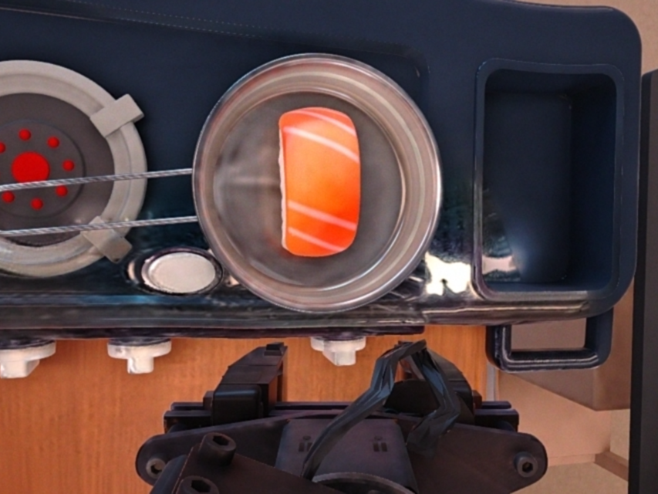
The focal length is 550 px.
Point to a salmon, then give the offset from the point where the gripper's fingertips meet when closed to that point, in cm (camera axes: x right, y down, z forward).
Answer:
(331, 227), offset (-0.3, -5.5, 0.6)

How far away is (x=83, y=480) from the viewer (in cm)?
26.0

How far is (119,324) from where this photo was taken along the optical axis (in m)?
0.224

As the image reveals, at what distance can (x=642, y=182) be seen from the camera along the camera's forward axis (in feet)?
1.142

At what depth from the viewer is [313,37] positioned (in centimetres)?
23.9

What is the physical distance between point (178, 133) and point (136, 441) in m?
0.148

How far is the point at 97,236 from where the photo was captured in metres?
0.214

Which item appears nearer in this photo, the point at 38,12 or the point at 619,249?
the point at 38,12

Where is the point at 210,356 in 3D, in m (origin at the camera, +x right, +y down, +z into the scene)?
(-0.059, 0.054, 0.274)

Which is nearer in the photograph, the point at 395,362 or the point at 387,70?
the point at 395,362

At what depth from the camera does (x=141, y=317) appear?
0.223 meters

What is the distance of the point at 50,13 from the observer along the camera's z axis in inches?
8.51

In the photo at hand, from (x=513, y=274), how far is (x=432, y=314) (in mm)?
71

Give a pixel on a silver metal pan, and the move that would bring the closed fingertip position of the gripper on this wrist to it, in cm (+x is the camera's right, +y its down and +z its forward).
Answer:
(226, 168), offset (-4.6, -7.9, 2.3)

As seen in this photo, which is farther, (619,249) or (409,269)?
(619,249)

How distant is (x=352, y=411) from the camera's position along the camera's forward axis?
0.087 metres

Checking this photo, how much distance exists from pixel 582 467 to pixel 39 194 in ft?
4.134

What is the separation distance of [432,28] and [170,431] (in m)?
0.202

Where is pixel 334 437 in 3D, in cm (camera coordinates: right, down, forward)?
(0.1, 2.9, 8.3)
